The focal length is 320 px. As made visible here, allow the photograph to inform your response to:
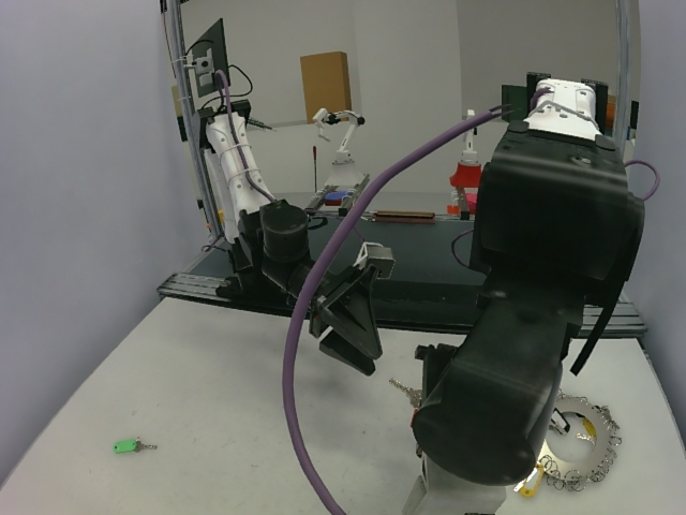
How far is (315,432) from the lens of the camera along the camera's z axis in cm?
41.0

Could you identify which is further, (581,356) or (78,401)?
(78,401)

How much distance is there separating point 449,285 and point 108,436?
74.2 centimetres

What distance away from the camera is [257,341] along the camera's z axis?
587 millimetres

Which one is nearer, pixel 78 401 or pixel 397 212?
pixel 78 401

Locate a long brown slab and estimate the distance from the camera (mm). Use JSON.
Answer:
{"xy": [379, 215], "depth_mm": 1013}

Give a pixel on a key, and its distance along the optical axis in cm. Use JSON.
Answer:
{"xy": [132, 447], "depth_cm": 36.6}

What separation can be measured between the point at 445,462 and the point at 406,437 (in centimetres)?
31.5

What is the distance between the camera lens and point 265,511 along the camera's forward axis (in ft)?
1.001

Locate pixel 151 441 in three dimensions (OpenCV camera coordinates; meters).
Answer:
(-0.304, 0.292, 0.387)

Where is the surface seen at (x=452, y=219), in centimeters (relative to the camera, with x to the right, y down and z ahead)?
(35.2, -12.2, 98.1)

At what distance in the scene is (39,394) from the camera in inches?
15.99

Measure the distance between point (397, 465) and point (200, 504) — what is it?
0.884 ft

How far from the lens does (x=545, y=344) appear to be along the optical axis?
0.099 meters

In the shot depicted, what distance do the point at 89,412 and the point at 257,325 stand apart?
0.399m

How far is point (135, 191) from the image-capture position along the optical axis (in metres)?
0.690

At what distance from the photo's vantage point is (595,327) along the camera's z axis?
11.1cm

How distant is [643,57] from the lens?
0.384 m

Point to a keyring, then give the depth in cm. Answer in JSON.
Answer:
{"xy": [596, 425], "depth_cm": 31.8}

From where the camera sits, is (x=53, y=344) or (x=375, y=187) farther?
(x=53, y=344)
